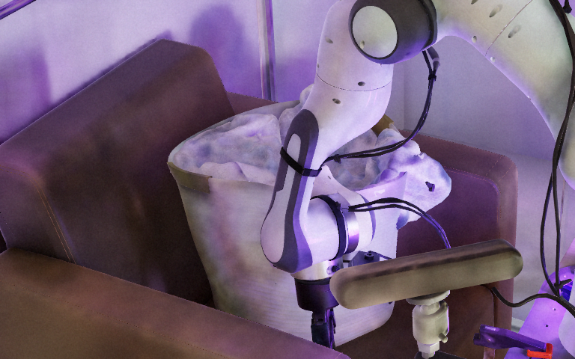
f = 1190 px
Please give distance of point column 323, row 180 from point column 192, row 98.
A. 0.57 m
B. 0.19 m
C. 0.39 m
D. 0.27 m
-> A
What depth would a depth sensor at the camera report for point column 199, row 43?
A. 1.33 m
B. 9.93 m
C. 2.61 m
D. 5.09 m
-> C
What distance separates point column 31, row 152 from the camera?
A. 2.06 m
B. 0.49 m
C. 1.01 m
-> A
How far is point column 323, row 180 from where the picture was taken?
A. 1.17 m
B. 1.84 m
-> B
